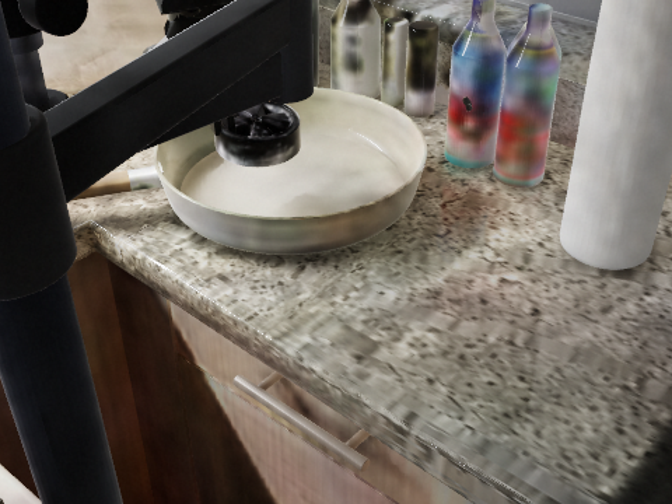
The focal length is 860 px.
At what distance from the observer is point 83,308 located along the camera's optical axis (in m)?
0.974

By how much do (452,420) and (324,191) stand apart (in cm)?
34.6

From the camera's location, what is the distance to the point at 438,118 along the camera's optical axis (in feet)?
3.551

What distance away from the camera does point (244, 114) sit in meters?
0.879

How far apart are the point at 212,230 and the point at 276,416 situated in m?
0.200

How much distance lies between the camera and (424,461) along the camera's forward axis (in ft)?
2.175

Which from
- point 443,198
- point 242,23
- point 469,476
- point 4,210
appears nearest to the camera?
point 4,210

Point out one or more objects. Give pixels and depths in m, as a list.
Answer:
- water bottle [535, 58]: 0.863 m

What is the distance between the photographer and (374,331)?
0.751 m

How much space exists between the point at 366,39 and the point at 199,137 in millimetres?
248

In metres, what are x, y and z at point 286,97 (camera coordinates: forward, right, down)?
(0.476, -0.028, -0.086)

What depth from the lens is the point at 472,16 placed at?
2.951 feet

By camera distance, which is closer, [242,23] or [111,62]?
[242,23]

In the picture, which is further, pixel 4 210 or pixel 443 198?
pixel 443 198

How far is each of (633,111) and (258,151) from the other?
0.346 m

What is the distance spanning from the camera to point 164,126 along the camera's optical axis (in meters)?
0.374

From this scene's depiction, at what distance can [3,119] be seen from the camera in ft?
0.907

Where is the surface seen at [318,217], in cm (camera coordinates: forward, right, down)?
(79.6, -1.6, -3.2)
